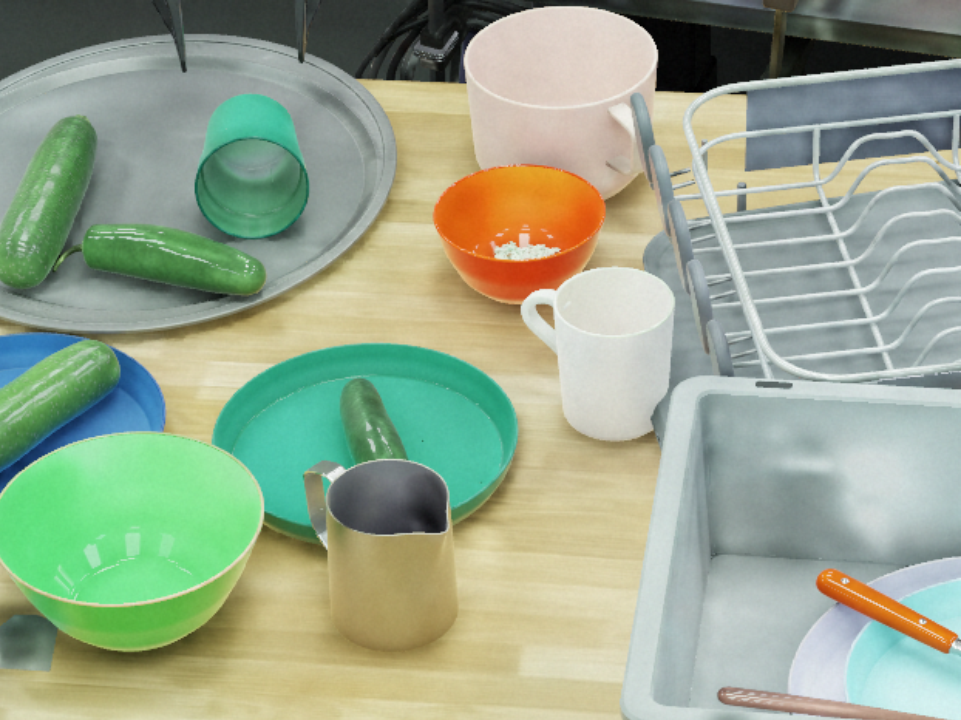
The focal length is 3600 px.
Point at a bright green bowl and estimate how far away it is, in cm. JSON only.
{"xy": [129, 580], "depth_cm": 210.6}
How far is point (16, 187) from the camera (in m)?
2.432
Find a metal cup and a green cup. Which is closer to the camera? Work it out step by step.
Metal cup: pixel (385, 532), depth ≈ 208.1 cm
Green cup: pixel (257, 186), depth ≈ 241.2 cm
Comparison: 208.1 < 241.2
Answer: metal cup
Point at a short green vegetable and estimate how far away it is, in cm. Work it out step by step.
Position in the image: (115, 255)
Edge pixels: (158, 282), (166, 227)
Size in pixels = √((166 - 158)² + (282 - 227)²) = 56 px
Actual size ≈ 3.6 cm
Distance = focal length × actual size / size in pixels = 3600 × 3.6 / 56 = 231.4 cm
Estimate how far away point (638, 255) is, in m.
2.336
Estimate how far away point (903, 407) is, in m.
2.006
